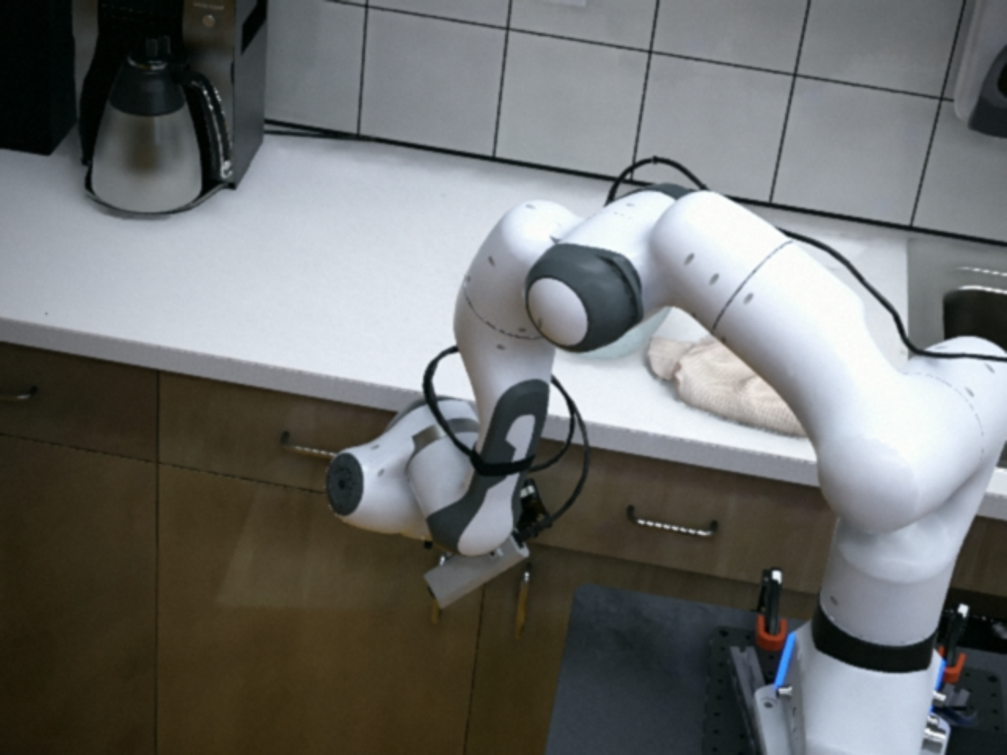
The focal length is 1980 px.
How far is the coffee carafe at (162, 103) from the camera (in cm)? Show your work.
Real size ~ 23.1 cm
Edge pixels: (162, 33), (162, 212)
Apparent size = 212 - 33 = 179 px
Depth = focal length * real size / apparent size = 1980 * 23.1 / 179 = 255.5 cm
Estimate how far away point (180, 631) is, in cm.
264.4
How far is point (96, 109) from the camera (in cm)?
271.2
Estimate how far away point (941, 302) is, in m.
2.646
